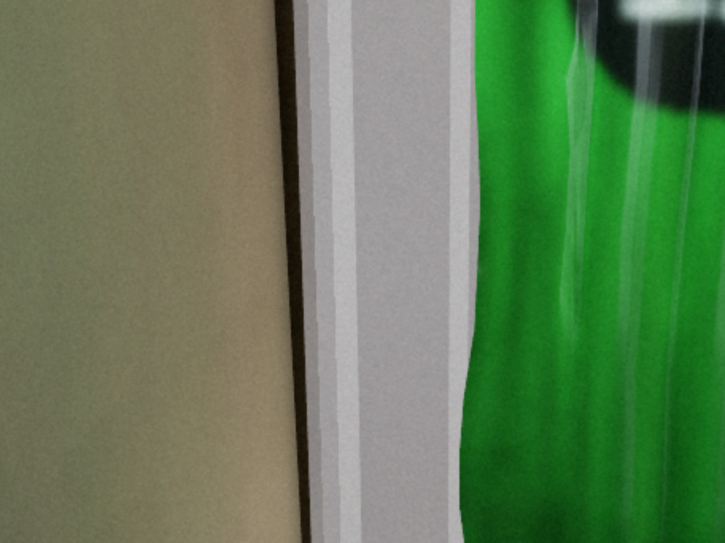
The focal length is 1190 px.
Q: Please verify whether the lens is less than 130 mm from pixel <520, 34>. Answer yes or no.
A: Yes.
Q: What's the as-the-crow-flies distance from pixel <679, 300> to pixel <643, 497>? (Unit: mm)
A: 18 mm.
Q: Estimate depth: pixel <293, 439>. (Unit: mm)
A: 145 mm.
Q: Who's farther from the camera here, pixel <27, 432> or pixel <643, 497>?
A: Pixel <643, 497>.
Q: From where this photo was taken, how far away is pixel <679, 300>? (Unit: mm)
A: 101 mm.
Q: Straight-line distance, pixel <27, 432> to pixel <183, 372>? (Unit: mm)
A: 30 mm.
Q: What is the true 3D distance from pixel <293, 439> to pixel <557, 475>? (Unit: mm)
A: 44 mm.
